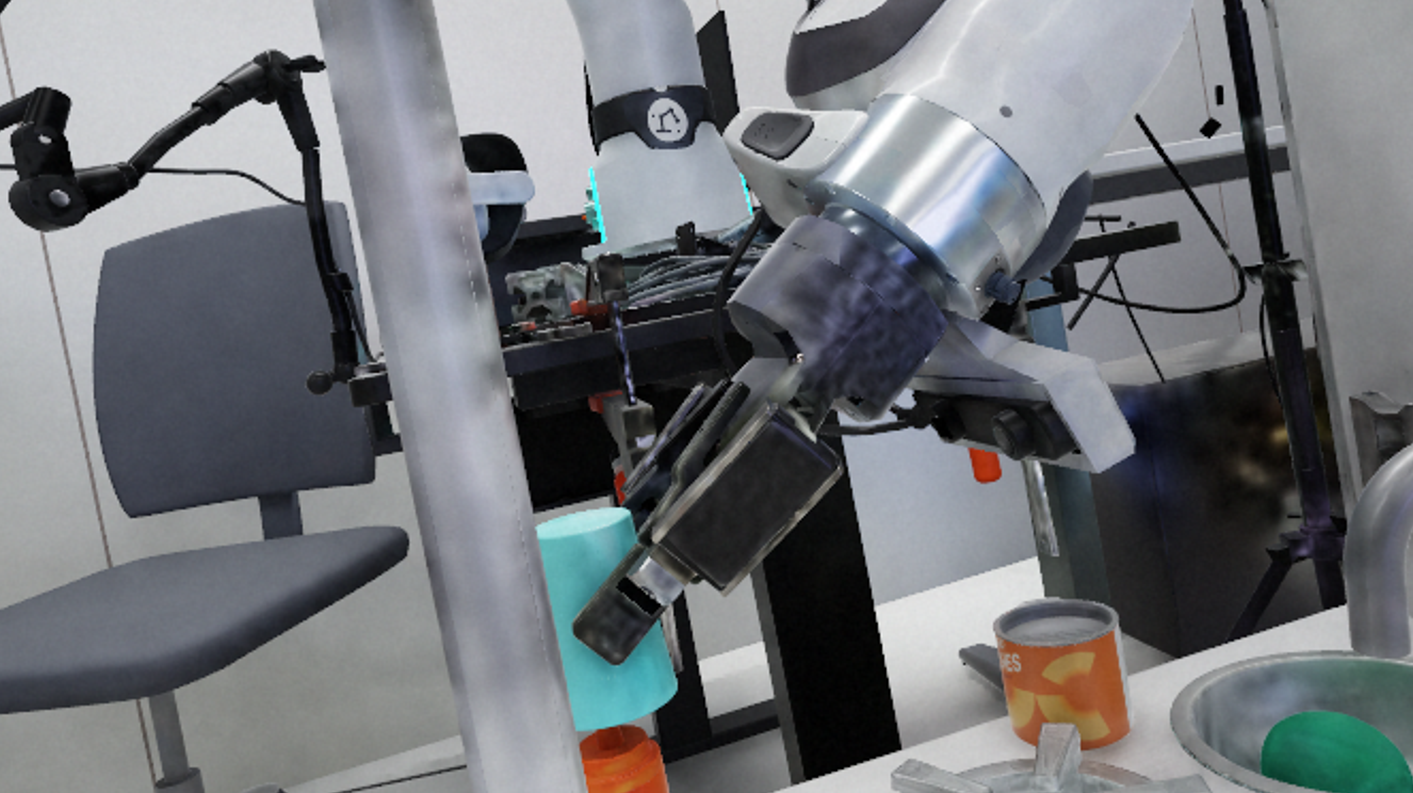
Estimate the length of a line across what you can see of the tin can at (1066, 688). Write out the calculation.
True size ≈ 6.3 cm
Opposite edges: (1006, 698), (1127, 679)
Size in pixels = sqrt((1127 - 1006)^2 + (698 - 679)^2) = 122 px
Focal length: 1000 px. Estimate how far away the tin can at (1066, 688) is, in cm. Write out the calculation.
Depth = focal length * true size / size in pixels = 1000 * 6.3 / 122 = 51.6 cm
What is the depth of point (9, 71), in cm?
158.8
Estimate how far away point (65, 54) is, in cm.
161.4
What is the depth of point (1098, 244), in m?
0.718
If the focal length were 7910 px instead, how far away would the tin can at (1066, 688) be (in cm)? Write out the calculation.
Depth = focal length * true size / size in pixels = 7910 * 6.3 / 122 = 408.5 cm
